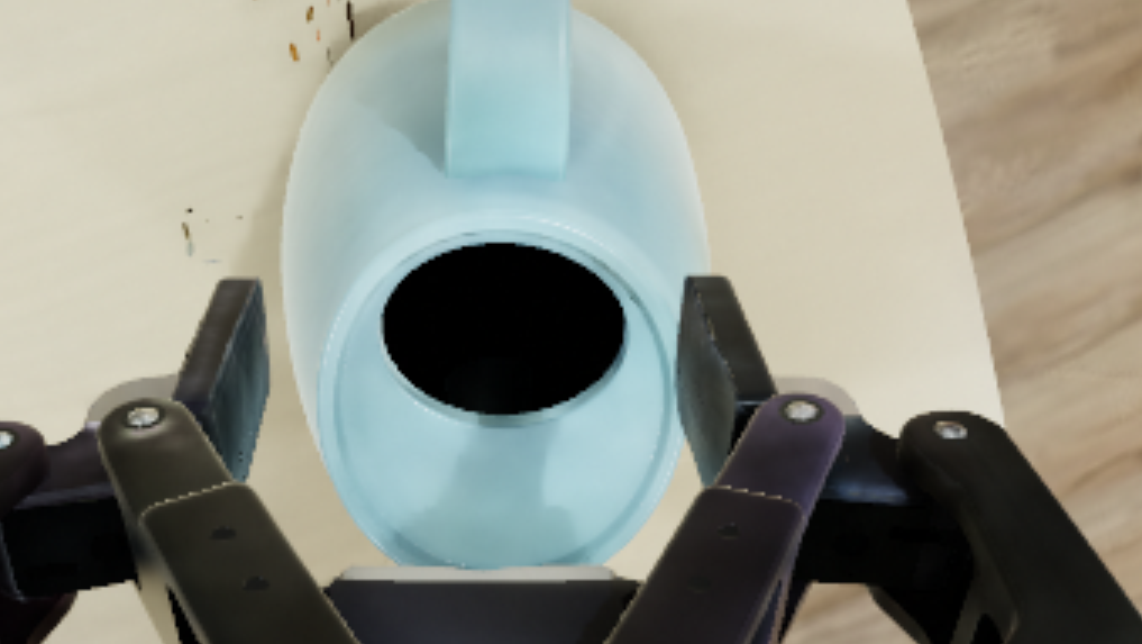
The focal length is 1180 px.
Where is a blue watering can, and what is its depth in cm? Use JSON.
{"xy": [446, 291], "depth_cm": 41.0}
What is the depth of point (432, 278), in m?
0.409
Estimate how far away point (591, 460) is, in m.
0.247
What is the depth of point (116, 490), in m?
0.133
